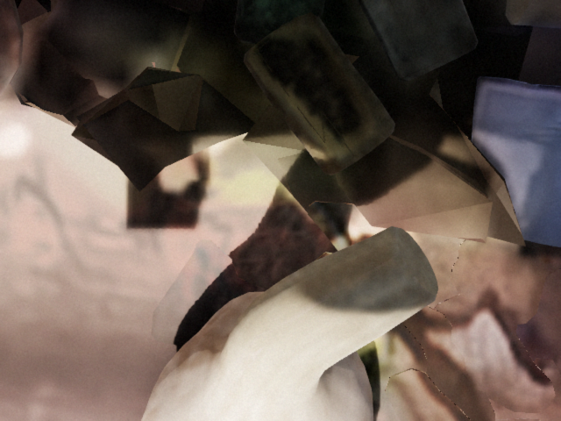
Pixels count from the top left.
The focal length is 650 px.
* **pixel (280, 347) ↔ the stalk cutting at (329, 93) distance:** 2 inches
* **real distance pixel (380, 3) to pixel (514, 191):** 2 inches
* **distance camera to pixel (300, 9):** 5 inches
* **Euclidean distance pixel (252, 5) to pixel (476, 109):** 2 inches
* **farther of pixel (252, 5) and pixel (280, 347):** Pixel (252, 5)
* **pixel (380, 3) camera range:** 5 inches
